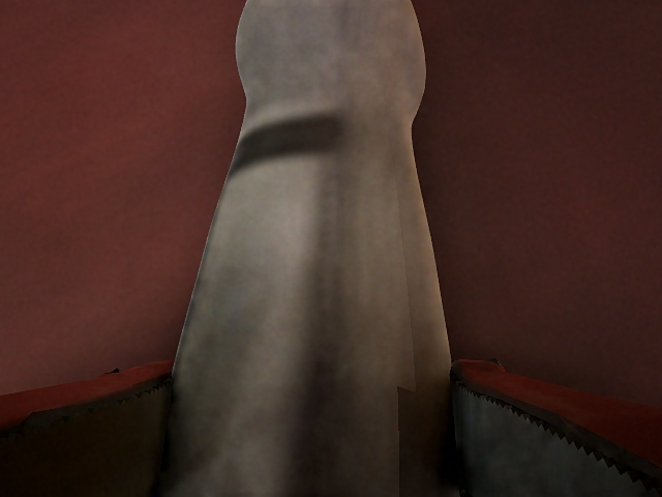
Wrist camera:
Query: i need the depth for the surface at [183, 457]
Use centimeters.
Result: 6.2 cm.
Query: How far is the surface at [601, 207] from me, looking through this camera? Use centimeters.
Result: 12.2 cm.
Query: How far from the camera would you say the surface at [504, 6] is? Use centimeters.
Result: 14.8 cm.
Query: Camera-wise, the surface at [78, 48] or the surface at [194, 312], which is closer?
Result: The surface at [194, 312].
